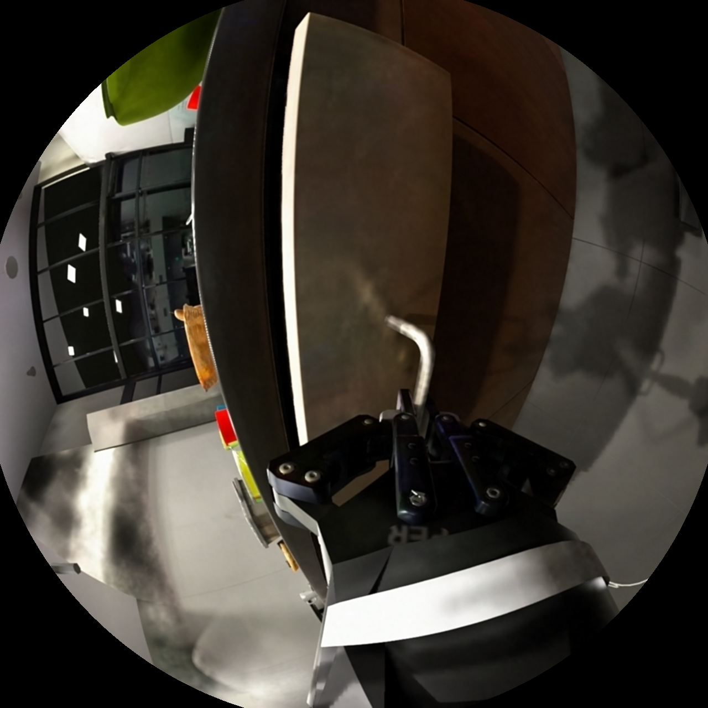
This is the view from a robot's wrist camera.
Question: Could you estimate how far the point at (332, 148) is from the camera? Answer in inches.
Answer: 3.6in

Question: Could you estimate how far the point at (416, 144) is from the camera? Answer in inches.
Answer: 4.3in

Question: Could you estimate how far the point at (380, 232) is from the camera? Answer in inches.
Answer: 4.9in

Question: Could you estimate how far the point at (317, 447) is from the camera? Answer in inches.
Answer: 3.8in

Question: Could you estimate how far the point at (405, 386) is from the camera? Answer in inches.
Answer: 7.7in

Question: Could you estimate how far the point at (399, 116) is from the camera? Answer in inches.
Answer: 3.8in

